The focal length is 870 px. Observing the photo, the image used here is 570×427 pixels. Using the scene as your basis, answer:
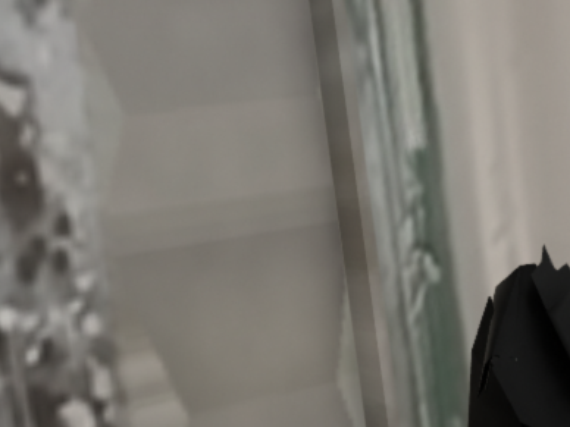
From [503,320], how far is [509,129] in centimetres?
13.5

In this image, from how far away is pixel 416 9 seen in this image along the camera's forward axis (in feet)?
0.756

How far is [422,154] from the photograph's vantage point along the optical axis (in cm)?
23.2

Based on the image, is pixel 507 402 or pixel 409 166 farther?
pixel 409 166

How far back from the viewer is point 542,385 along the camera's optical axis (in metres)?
0.105

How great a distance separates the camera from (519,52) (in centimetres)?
24.1

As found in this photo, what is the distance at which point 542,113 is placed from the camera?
24.4 centimetres

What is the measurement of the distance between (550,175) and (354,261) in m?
0.061

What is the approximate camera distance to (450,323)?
0.237m

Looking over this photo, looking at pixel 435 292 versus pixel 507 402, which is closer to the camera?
pixel 507 402

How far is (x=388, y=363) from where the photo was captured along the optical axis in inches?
9.07

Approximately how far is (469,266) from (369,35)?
0.221ft

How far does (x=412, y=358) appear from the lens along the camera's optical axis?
9.16 inches

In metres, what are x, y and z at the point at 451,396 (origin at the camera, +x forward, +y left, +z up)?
(0.238, -0.045, -0.050)

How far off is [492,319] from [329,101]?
0.398 ft

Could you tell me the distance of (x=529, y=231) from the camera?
0.244m

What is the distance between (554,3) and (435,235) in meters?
0.073

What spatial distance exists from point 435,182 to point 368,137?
2.3 cm

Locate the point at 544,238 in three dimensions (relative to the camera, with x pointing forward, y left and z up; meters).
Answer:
(0.245, -0.072, -0.007)

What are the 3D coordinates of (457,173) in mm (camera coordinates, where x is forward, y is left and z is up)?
(236, -46, 11)

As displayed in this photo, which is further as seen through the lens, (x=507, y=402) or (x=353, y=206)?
(x=353, y=206)
